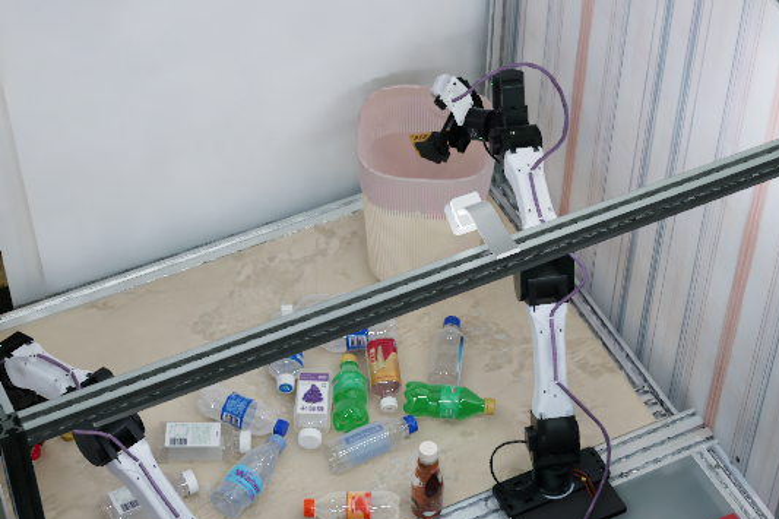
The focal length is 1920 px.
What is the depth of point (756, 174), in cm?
243.4
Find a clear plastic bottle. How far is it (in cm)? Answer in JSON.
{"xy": [335, 510], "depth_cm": 319.3}
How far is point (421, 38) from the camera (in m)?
3.59
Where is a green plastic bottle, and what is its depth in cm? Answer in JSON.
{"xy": [348, 383], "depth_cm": 335.3}
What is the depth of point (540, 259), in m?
2.34
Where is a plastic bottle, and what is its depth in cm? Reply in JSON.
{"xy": [304, 413], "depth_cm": 333.6}
